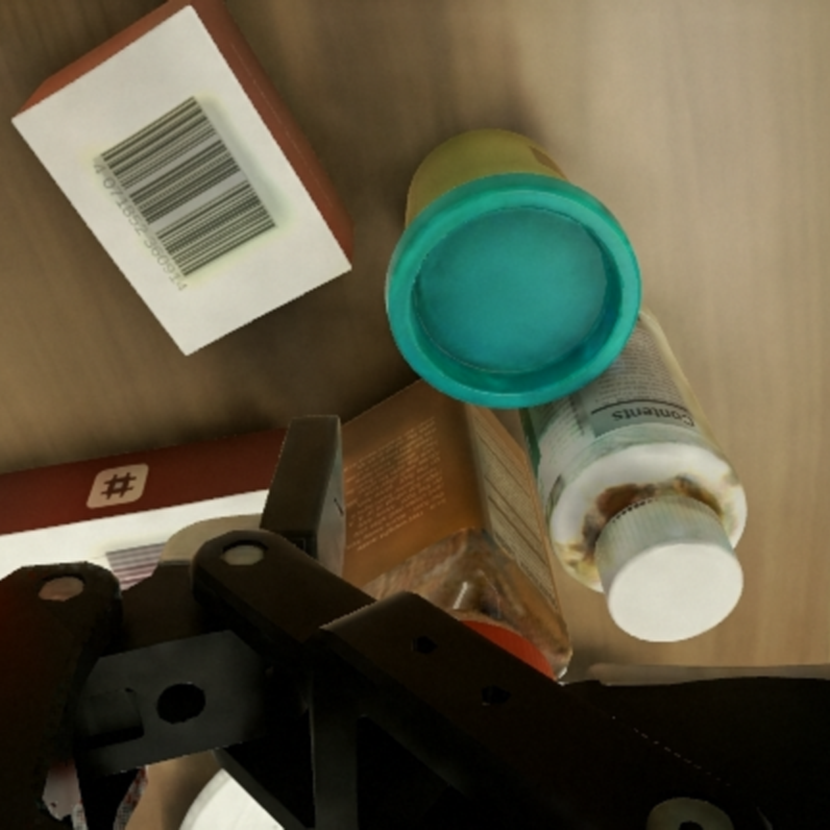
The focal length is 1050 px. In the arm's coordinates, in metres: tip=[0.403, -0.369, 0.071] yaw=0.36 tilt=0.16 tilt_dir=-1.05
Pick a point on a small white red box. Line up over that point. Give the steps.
Small white red box: pixel (191, 214)
Where the gripper would land: (554, 288)
Offset right in the picture ≈ -0.077 m
Offset up in the picture ≈ 0.010 m
Picture right, in the arm's axes = (cos(yaw), sin(yaw)) = (cos(0.36), sin(0.36)) = (0.936, 0.352)
Picture up, in the arm's axes = (-sin(yaw), cos(yaw)) = (-0.352, 0.936)
Move = offset right * picture right + offset up * picture up = -0.077 * (0.936, 0.352) + 0.010 * (-0.352, 0.936) = (-0.076, -0.018) m
Goal = tip + move = (0.403, -0.369) + (-0.076, -0.018) = (0.327, -0.387) m
Length of the move = sqrt((-0.076)^2 + (-0.018)^2) = 0.078 m
Lined up to begin with (within 0.02 m)? 0.078 >= 0.02, so no
